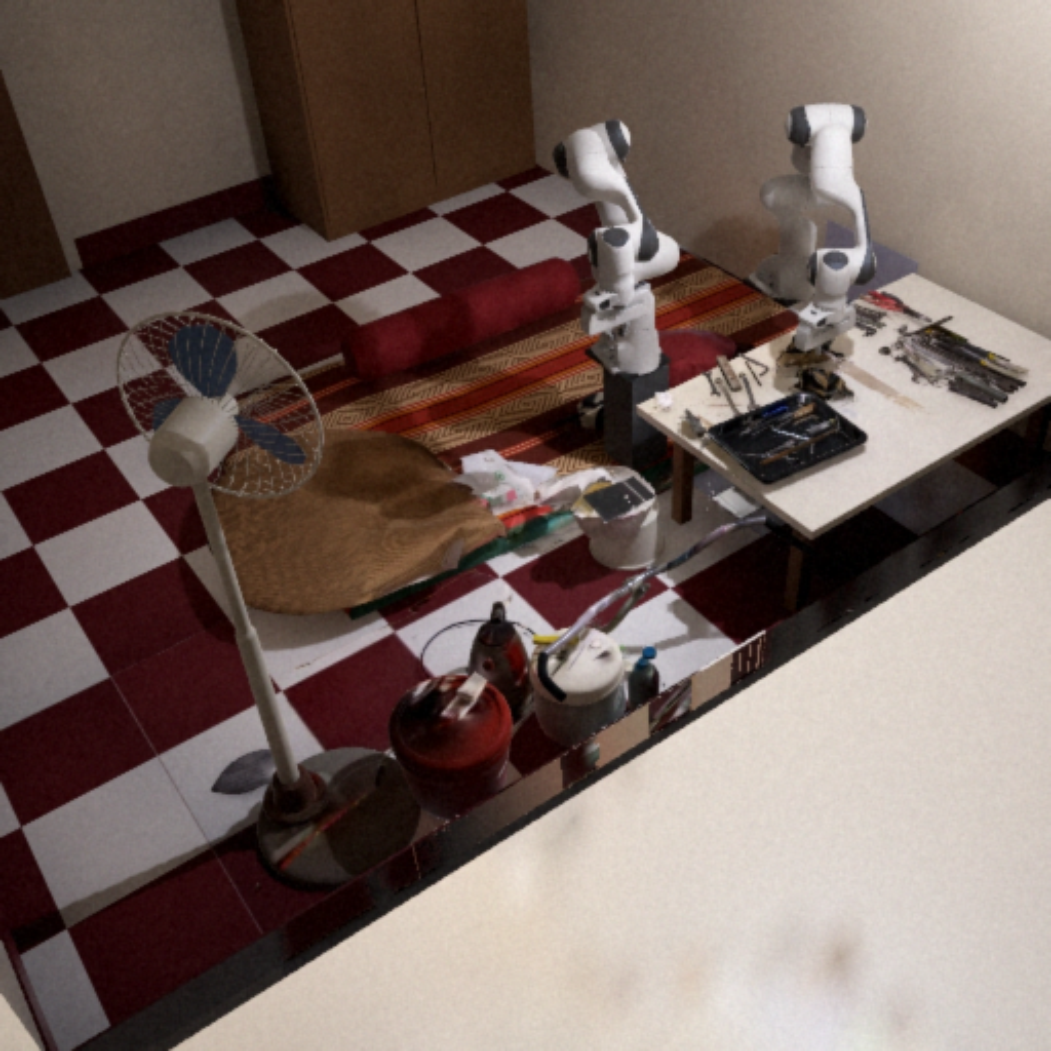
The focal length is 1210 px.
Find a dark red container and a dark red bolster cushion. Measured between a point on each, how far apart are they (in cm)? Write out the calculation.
Dark red container: pixel (450, 754), depth ≈ 273.5 cm
Dark red bolster cushion: pixel (378, 343), depth ≈ 409.7 cm
Offset in the image plane ≈ 118.1 cm
Depth offset = 409.7 - 273.5 = 136.2 cm
Distance = √(offset in the image plane² + depth offset²) = √(118.1² + 136.2²) = 180.3 cm
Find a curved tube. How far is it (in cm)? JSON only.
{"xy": [549, 651], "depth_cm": 282.6}
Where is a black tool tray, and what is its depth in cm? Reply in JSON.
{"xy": [733, 444], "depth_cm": 325.8}
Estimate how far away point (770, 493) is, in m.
3.12
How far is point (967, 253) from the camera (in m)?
3.72
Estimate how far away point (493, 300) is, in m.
4.25
